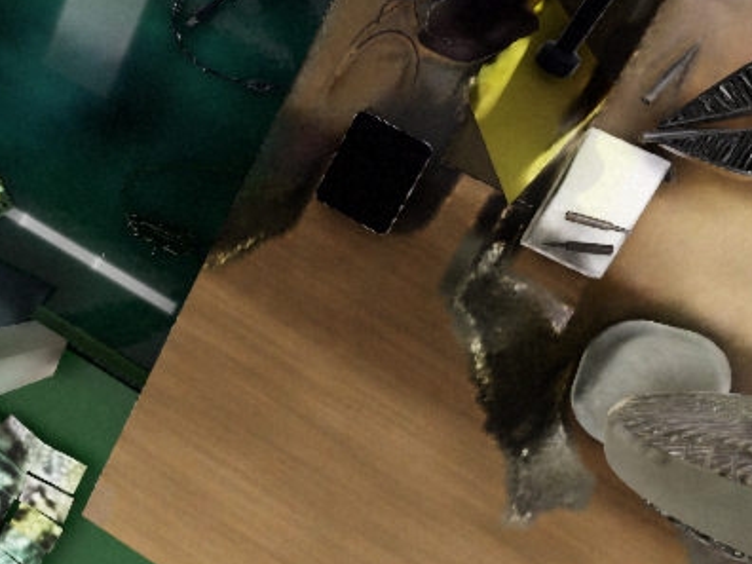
Q1. Estimate depth: the white block at pixel (620, 173).
A1. About 12.1 in

Q2. How wide does the white block at pixel (620, 173) measure?
A2. About 2.3 in

Q3. Actual length of the white block at pixel (620, 173), please.
A3. About 3.4 in

